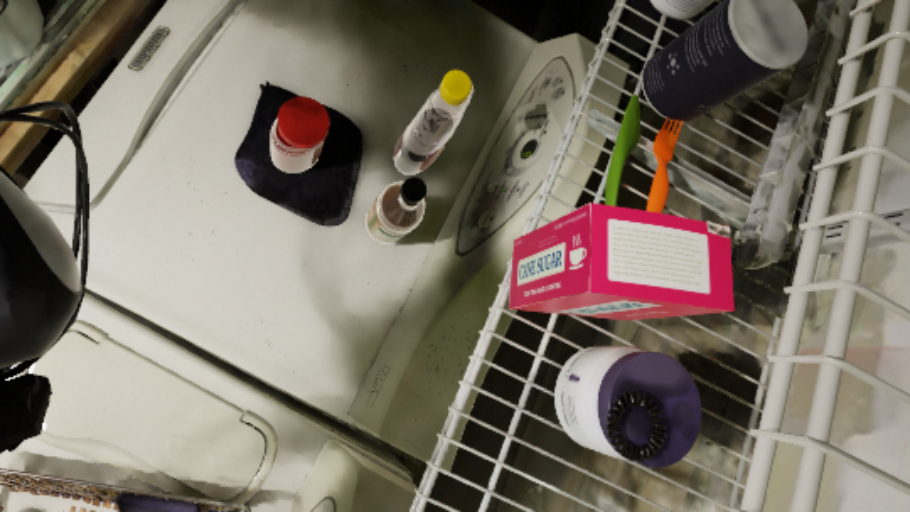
[request] Would the dark blue canister at <690, 81> go between two walls 5 inches apart? Answer yes or no.
[reply] Yes.
[request] How far away from the viewer does the clear bottle at <425, 147> sit?
[reply] About 30.5 inches.
[request] What distance separates the pink sugar box at <653, 258> from the camera?
[reply] About 16.9 inches.
